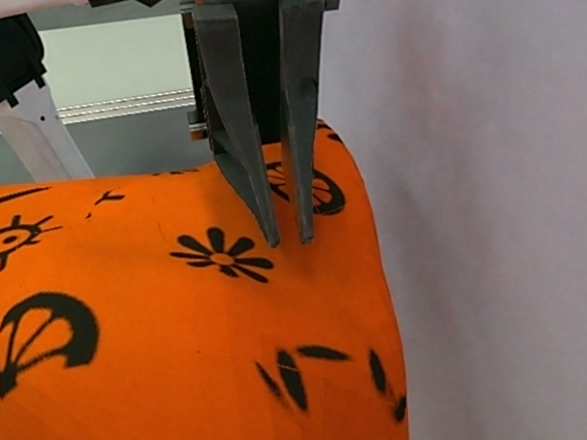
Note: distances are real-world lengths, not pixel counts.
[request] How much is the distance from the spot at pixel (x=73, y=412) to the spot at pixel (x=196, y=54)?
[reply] 18.9 centimetres
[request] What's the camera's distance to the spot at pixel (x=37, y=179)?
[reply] 56.5 centimetres
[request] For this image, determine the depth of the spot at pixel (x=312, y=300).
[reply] 26.1 centimetres
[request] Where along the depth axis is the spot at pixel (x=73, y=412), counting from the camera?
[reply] 18.5 centimetres
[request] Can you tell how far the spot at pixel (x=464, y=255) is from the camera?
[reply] 33.7 centimetres
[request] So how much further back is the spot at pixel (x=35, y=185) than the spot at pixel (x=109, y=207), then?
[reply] 5.4 centimetres
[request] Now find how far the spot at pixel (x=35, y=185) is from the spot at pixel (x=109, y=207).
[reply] 9.6 centimetres
